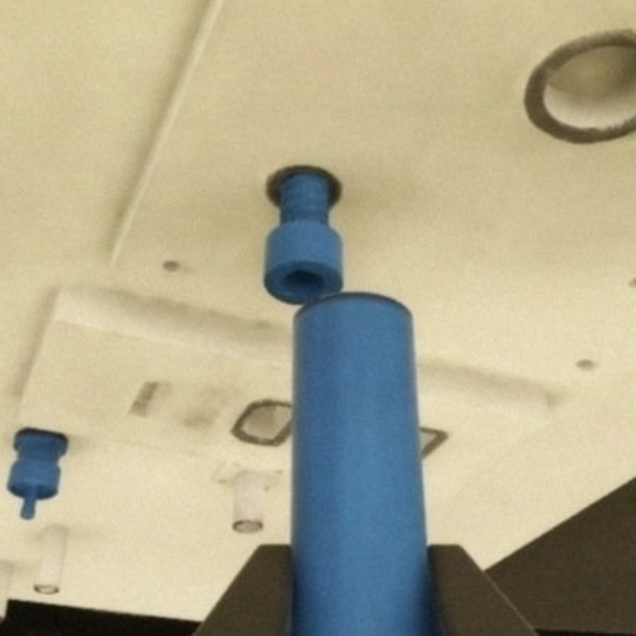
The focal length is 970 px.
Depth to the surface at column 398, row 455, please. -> 110 mm
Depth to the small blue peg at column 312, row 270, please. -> 145 mm
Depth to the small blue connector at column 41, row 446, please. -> 248 mm
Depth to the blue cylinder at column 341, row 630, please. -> 100 mm
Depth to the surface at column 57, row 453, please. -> 250 mm
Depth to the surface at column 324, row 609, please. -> 102 mm
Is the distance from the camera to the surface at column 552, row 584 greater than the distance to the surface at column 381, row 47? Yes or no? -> Yes
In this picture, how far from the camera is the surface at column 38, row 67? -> 148 mm
